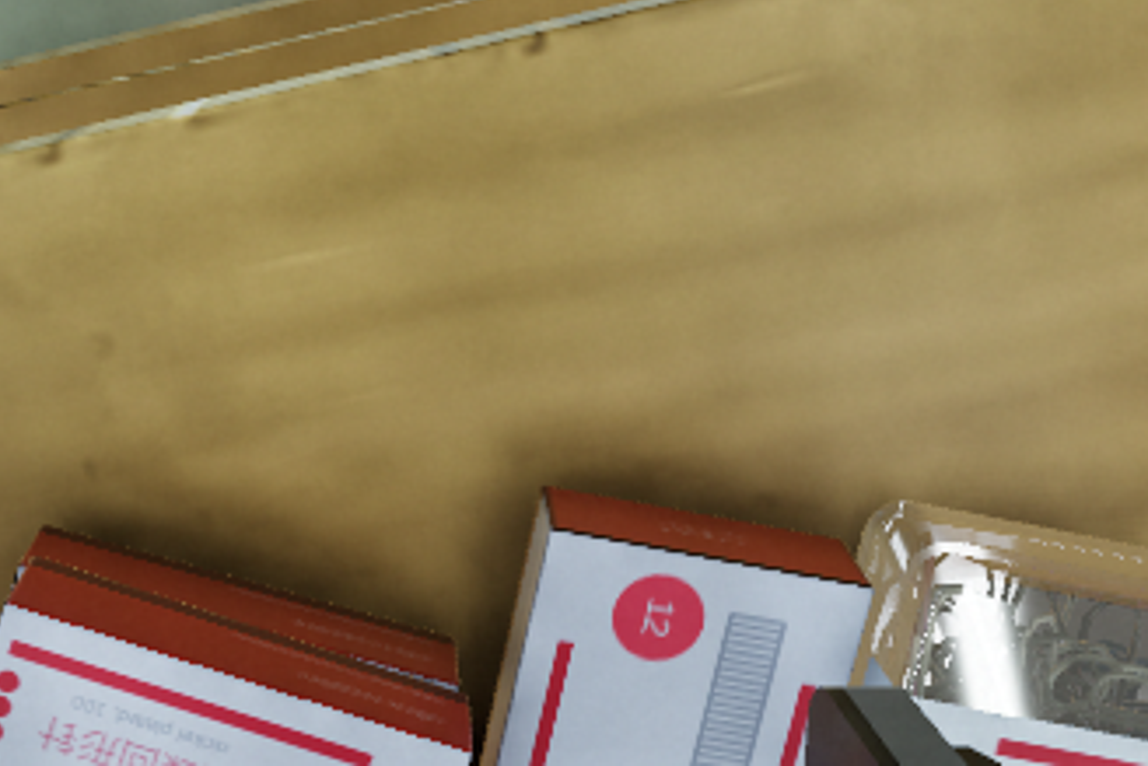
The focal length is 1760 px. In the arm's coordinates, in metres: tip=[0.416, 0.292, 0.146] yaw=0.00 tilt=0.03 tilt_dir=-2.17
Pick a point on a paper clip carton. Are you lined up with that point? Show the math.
Paper clip carton: at (341, 634)
Spot straight below the gripper: (343, 519)
Gap right in the picture ≈ 0.001 m
Gap up in the picture ≈ -0.011 m
Picture right, in the arm's axes = (cos(yaw), sin(yaw)) = (cos(0.00), sin(0.00)) = (1.000, 0.000)
Picture up, in the arm's axes = (-sin(yaw), cos(yaw)) = (0.000, 1.000)
Move = gap right * picture right + gap up * picture up = 0.001 * (1.000, 0.000) + (-0.011) * (0.000, 1.000) = (0.001, -0.011) m
Target = tip + move = (0.416, 0.292) + (0.001, -0.011) = (0.417, 0.281) m
Length of the move = sqrt(0.001^2 + (-0.011)^2) = 0.011 m
Lined up (within 0.02 m)? 0.011 < 0.02, so yes
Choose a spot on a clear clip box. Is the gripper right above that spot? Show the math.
Clear clip box: at (904, 536)
Spot straight below the gripper: (343, 519)
Gap right in the picture ≈ 0.066 m
Gap up in the picture ≈ 0.003 m
Picture right, in the arm's axes = (cos(yaw), sin(yaw)) = (cos(0.00), sin(0.00)) = (1.000, 0.000)
Picture up, in the arm's axes = (-sin(yaw), cos(yaw)) = (0.000, 1.000)
Move = gap right * picture right + gap up * picture up = 0.066 * (1.000, 0.000) + 0.003 * (0.000, 1.000) = (0.066, 0.003) m
Target = tip + move = (0.416, 0.292) + (0.066, 0.003) = (0.482, 0.295) m
Length of the move = sqrt(0.066^2 + 0.003^2) = 0.066 m
Lined up (within 0.02 m)? 0.066 >= 0.02, so no
